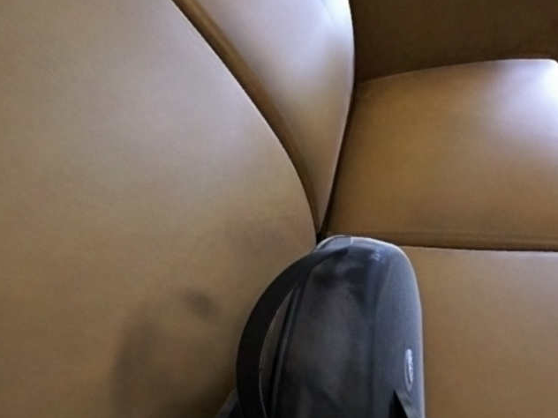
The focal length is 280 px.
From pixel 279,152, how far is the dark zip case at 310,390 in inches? Approximately 10.2 inches
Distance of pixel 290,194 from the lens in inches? Approximately 13.9 inches
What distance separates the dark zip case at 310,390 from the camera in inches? Approximately 5.5 inches
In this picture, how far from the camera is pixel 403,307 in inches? Approximately 8.0 inches
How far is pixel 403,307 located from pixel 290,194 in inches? Approximately 7.6 inches
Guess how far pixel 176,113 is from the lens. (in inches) Approximately 9.1 inches
